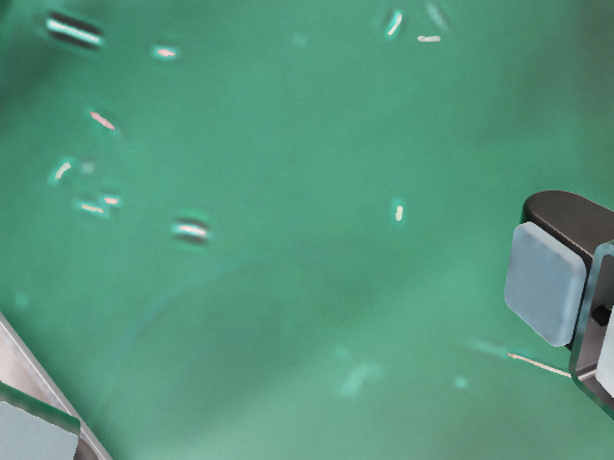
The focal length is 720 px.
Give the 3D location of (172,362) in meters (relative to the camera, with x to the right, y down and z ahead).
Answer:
(-0.036, 0.035, 0.191)

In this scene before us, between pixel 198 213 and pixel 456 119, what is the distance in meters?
0.074

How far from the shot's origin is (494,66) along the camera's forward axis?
193mm

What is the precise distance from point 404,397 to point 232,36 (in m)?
0.107

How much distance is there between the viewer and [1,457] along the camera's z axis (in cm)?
15.6

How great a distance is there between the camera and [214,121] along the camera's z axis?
192 mm

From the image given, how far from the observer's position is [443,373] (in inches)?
7.55

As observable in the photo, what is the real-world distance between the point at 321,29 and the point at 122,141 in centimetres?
6.1

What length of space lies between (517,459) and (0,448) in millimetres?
129

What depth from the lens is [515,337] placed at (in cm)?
19.2

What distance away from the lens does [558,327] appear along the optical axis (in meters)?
0.143

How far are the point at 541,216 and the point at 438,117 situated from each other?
5.6 centimetres

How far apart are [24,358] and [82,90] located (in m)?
0.072

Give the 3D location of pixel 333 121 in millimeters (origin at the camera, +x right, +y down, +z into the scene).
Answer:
(7, -29, 193)

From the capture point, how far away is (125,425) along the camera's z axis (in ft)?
0.626

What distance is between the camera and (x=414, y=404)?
0.629 feet

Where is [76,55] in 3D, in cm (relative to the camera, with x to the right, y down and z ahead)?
(-6.2, -4.7, 19.2)

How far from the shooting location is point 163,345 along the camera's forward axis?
0.628 ft
